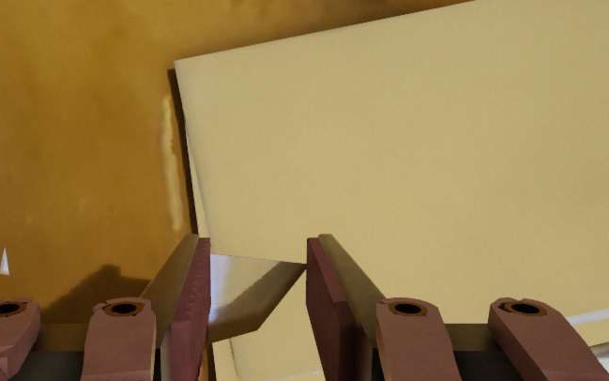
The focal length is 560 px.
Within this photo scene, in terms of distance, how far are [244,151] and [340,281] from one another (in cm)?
13.7

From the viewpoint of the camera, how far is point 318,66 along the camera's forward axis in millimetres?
247

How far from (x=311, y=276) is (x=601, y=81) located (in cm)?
19.1

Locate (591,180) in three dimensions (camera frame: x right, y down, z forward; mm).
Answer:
(128, -4, 269)

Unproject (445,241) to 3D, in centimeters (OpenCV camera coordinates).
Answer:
(6.3, 2.3, 26.3)

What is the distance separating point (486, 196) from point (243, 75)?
0.12 m

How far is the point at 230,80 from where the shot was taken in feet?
0.80

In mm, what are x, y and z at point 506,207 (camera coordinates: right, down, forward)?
(90, 8, 265)

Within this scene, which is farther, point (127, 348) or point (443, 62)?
point (443, 62)

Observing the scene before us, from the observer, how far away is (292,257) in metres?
0.25

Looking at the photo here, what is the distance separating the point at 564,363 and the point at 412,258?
18.8 centimetres

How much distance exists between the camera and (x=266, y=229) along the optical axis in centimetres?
25.1

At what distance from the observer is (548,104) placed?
0.26 metres

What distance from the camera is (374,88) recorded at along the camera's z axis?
25.1 cm

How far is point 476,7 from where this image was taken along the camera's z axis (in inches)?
9.99

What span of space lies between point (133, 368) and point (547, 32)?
247 mm

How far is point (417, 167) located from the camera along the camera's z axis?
25.7cm

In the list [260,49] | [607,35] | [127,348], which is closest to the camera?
[127,348]

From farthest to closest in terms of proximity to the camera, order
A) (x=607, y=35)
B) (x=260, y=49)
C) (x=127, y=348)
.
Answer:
(x=607, y=35), (x=260, y=49), (x=127, y=348)

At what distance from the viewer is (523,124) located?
0.26 meters

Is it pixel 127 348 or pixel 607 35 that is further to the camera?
pixel 607 35
